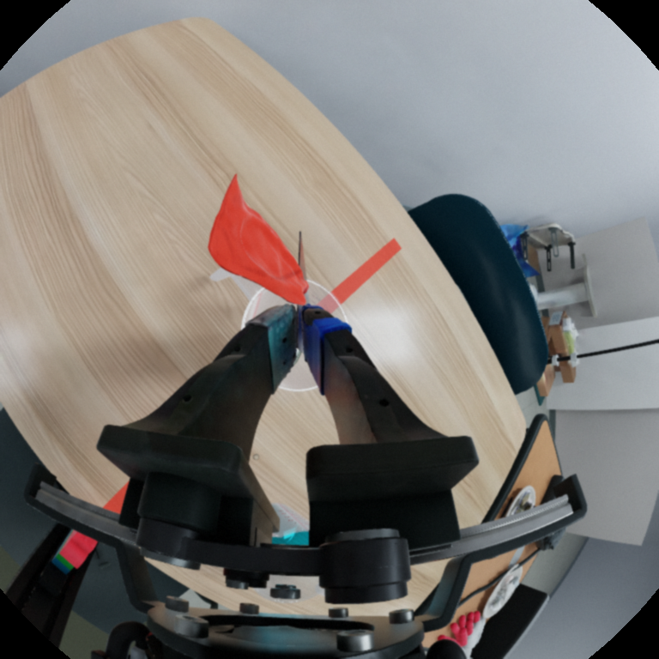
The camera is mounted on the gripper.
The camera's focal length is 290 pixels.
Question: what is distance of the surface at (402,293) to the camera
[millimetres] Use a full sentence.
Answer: The camera is separated from the surface at (402,293) by 402 millimetres.

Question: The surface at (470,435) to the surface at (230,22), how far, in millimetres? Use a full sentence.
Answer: The surface at (470,435) and the surface at (230,22) are 1006 millimetres apart.

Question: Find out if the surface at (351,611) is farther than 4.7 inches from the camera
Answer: yes

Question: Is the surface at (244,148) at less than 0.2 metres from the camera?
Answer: no

